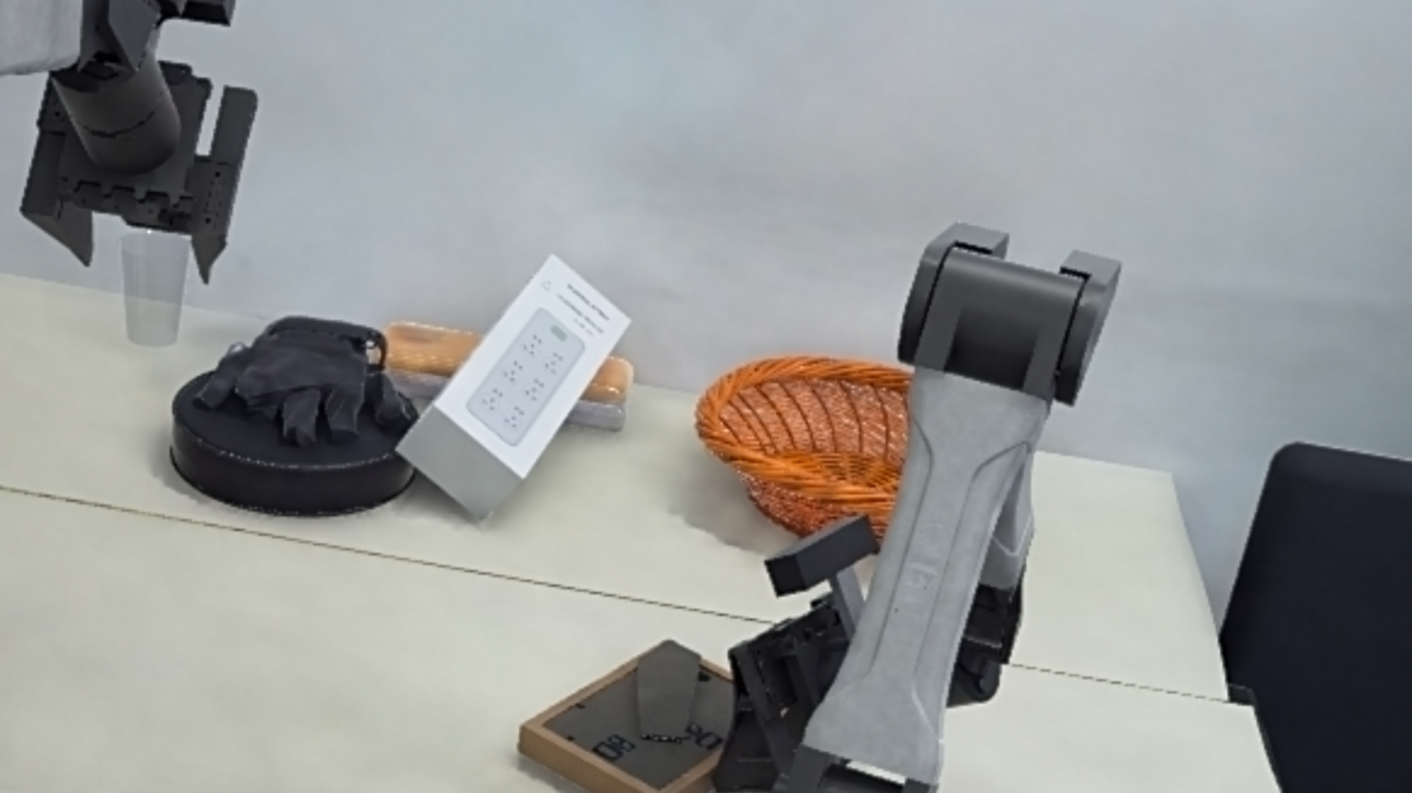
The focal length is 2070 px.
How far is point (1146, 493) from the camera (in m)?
1.936
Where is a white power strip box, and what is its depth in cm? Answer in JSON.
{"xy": [498, 418], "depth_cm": 169.6}
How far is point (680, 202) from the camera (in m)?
1.935
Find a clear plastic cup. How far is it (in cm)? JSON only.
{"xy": [161, 287], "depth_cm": 189.4}
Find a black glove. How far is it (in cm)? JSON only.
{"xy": [309, 362], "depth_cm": 174.4}
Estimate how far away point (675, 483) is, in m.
1.823
